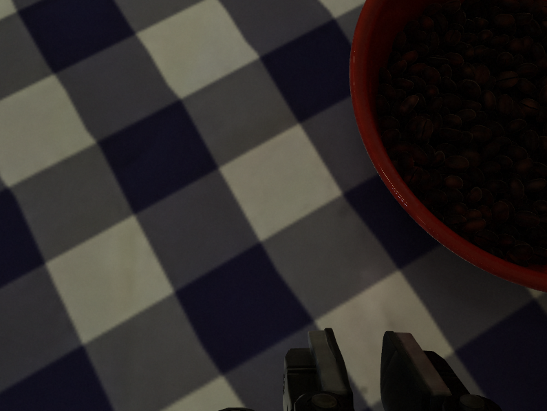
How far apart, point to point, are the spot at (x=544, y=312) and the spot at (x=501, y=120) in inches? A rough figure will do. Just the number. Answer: 3
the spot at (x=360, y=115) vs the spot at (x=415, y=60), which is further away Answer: spot at (x=415, y=60)
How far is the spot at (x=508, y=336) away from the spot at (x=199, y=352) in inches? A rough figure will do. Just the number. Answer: 5
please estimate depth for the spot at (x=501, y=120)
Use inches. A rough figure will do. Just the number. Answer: 11
